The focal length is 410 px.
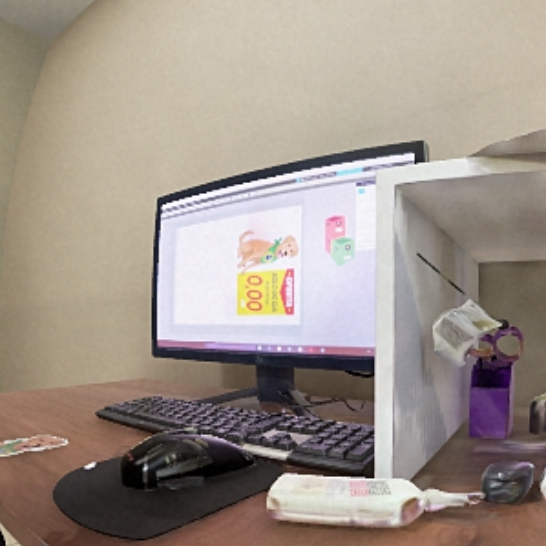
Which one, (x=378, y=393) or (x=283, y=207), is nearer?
(x=378, y=393)

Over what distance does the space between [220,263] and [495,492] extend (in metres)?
0.578

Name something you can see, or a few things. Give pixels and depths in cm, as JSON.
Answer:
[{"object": "black keyboard", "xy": [280, 439], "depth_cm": 41.5}]

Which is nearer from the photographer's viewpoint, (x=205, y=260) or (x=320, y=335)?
(x=320, y=335)

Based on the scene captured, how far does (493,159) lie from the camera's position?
26.7cm

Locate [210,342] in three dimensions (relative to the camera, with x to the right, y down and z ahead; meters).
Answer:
(-0.112, 0.120, 0.727)

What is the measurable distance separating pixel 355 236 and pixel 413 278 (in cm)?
25.0

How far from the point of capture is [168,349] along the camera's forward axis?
0.790m

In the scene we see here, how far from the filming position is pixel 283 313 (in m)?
0.641

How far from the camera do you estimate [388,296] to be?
0.305 meters

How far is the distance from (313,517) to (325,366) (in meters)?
0.352

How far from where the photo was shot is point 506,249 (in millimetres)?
514

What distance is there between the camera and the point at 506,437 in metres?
0.403

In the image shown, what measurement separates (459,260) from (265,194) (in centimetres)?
33.4

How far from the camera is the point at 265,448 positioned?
1.302 ft

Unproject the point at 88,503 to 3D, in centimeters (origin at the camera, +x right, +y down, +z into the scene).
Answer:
(-15.5, 17.0, 27.1)

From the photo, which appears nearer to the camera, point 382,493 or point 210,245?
point 382,493

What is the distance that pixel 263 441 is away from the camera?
40.5 cm
